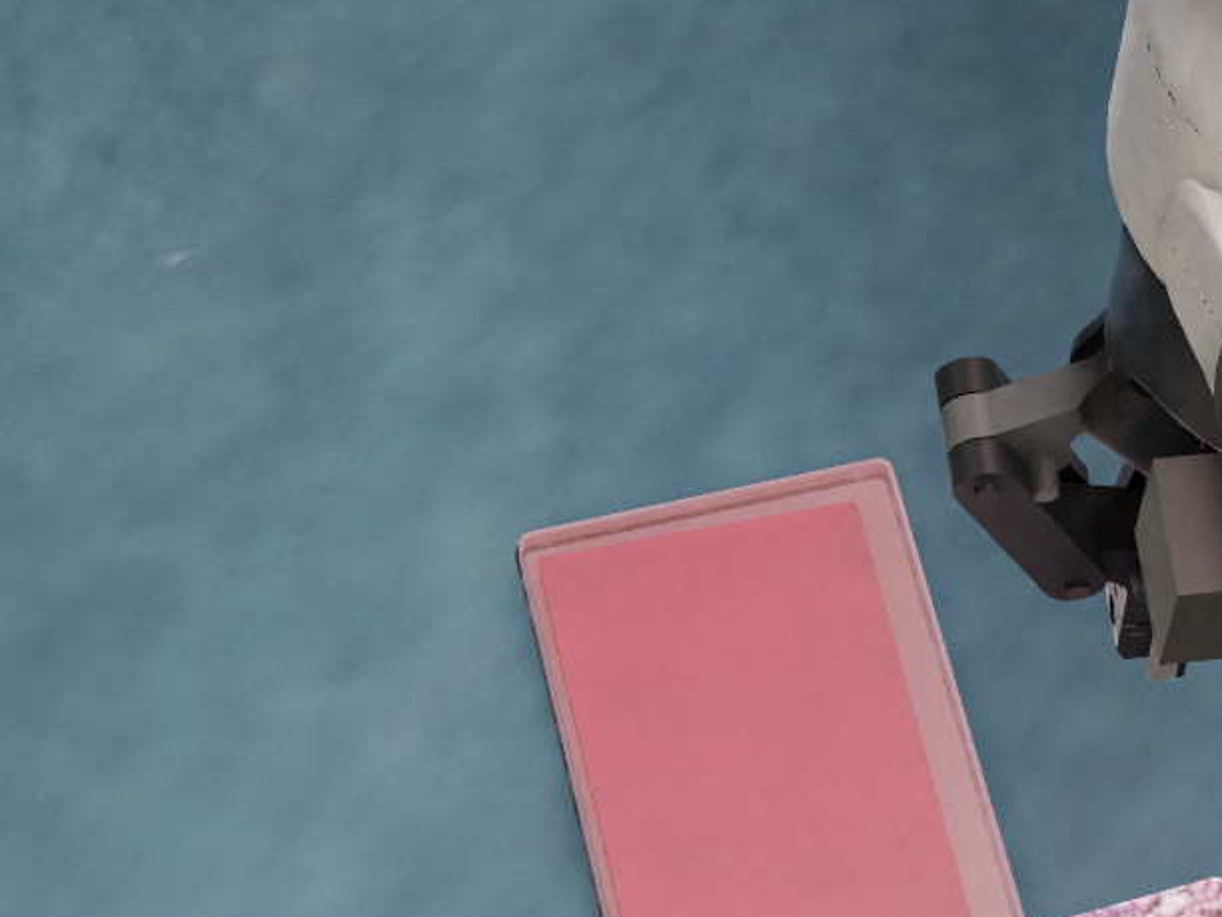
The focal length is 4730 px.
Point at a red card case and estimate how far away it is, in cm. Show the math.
Location: (733, 626)
Edge pixels: (581, 833), (972, 740)
Span in the image = sqrt((972 - 581)^2 + (833 - 740)^2) = 402 px
Physical span ≈ 8.4 cm
Depth = focal length * physical span / span in the image = 4730 * 8.4 / 402 = 98.8 cm
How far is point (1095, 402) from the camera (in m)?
0.842
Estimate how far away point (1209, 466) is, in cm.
76.7
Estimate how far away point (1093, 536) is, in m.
0.897
